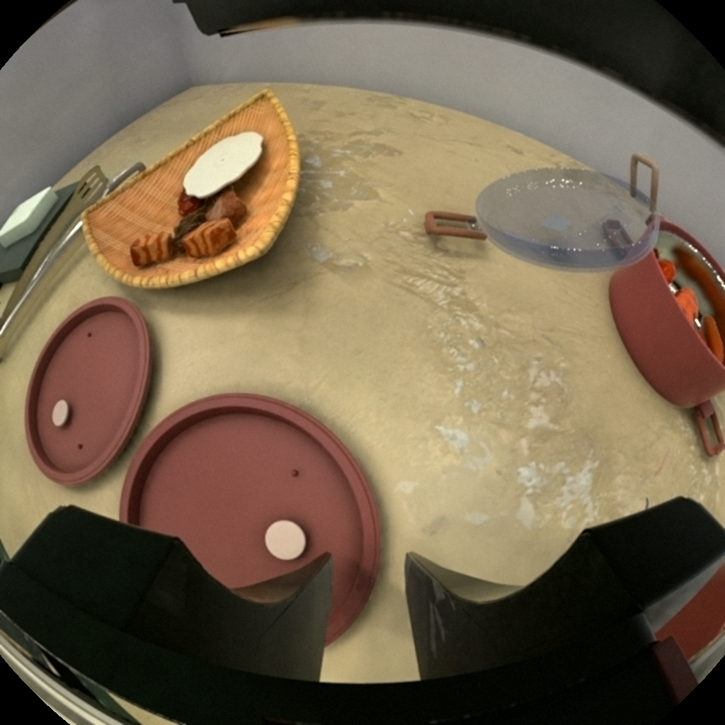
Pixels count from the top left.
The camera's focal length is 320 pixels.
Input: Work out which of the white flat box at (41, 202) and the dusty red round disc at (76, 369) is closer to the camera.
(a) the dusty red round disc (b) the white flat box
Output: (a)
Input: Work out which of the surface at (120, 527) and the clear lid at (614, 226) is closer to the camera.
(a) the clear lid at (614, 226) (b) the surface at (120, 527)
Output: (b)
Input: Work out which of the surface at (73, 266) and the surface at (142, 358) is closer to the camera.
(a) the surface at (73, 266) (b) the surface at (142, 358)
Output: (b)
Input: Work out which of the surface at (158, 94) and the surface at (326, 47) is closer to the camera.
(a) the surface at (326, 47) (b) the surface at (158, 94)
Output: (a)
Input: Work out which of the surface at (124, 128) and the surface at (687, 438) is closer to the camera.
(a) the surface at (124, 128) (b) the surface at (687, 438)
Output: (b)
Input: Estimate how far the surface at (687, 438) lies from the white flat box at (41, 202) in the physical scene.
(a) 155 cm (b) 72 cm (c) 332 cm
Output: (b)
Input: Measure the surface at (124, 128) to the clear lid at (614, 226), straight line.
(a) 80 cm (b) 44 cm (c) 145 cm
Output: (a)
